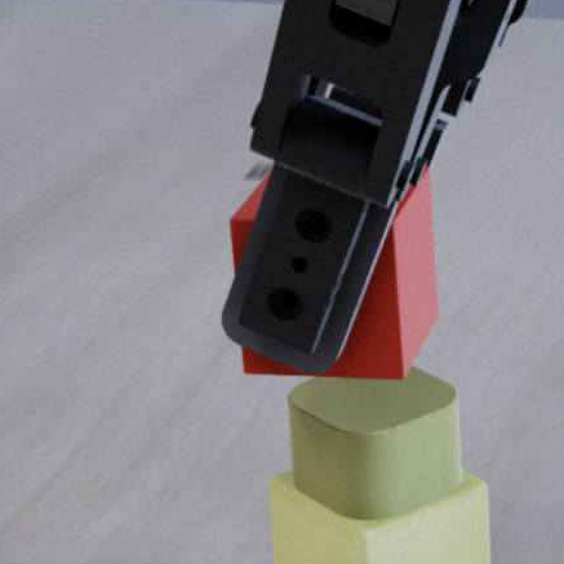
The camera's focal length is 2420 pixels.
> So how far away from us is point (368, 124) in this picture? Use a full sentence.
Point (368, 124) appears at a camera distance of 15.2 inches.
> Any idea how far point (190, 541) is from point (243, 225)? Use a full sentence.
The vector from point (190, 541) to point (243, 225) has a length of 4.8 inches.
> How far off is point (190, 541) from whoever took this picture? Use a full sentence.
From where the picture was taken, point (190, 541) is about 20.8 inches away.
